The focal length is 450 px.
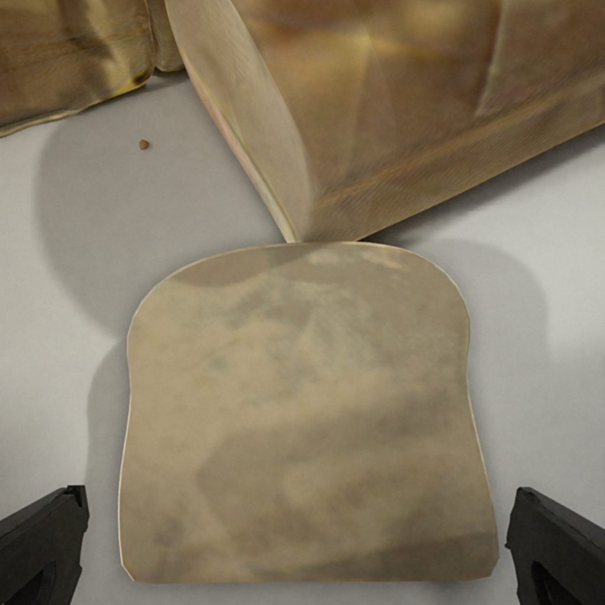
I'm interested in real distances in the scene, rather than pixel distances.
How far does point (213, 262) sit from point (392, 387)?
0.212ft

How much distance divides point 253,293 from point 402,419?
55mm

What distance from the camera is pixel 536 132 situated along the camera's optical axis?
0.492 ft

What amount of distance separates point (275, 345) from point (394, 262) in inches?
1.75

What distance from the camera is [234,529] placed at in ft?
0.37

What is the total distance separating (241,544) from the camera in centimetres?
11.3

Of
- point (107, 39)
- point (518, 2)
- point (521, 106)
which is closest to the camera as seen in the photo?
point (518, 2)

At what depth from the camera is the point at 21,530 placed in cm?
7.6

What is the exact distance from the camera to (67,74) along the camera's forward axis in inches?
7.04

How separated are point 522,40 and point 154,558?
0.496 feet

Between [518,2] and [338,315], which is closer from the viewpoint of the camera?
[518,2]

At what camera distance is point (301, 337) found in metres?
0.13

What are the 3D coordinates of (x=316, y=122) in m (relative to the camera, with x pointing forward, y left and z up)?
(0.100, -0.003, 0.040)

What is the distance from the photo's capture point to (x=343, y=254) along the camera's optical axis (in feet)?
0.45

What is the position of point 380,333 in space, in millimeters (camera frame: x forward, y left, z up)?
(130, -22, -9)

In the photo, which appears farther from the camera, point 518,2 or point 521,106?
point 521,106

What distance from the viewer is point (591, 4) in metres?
0.10
